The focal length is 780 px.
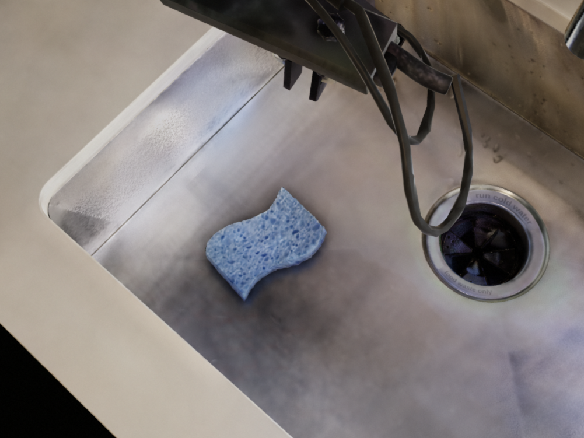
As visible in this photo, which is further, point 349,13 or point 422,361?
point 422,361

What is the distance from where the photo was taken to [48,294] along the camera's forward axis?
581 millimetres

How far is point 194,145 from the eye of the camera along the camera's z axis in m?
0.80

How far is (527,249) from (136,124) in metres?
0.40

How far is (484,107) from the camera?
82.9 cm

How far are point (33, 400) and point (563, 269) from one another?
100.8cm

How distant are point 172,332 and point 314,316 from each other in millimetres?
209

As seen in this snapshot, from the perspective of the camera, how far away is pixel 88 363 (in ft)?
1.84

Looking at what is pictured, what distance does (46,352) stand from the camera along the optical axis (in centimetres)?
56.4

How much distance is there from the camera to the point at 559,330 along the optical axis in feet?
2.44

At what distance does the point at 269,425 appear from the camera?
544 mm

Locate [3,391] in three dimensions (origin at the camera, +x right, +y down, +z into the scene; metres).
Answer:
(-0.525, 0.315, 1.407)

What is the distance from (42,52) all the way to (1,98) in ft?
0.18

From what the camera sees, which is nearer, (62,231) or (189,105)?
(62,231)

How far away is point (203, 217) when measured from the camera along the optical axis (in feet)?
2.57

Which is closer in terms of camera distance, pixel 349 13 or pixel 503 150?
pixel 349 13

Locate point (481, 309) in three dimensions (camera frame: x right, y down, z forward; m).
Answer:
(0.181, 0.087, 0.752)
